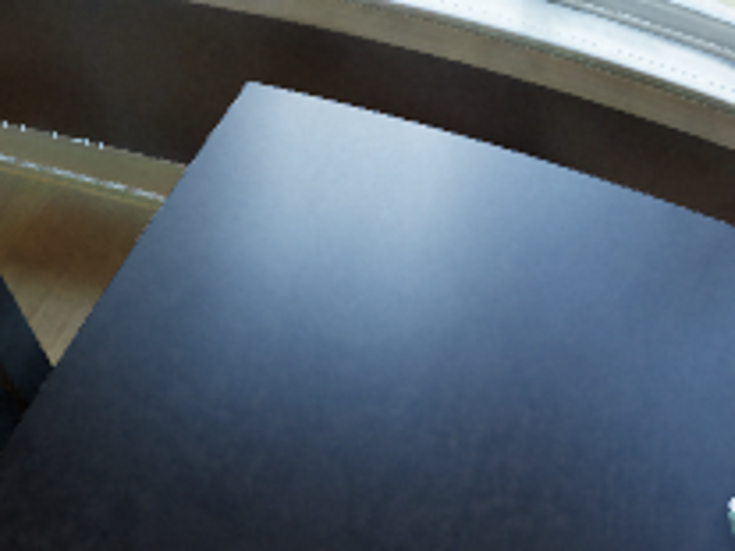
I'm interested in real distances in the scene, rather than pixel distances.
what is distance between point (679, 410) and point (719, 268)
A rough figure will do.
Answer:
about 5 in
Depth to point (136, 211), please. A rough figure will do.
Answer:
about 64 in
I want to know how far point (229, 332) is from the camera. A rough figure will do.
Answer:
about 20 in
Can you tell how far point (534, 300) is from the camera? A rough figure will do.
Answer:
about 22 in
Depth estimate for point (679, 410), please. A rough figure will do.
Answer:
about 20 in
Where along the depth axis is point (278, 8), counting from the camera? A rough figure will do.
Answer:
about 50 in
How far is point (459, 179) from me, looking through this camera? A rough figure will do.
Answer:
about 24 in
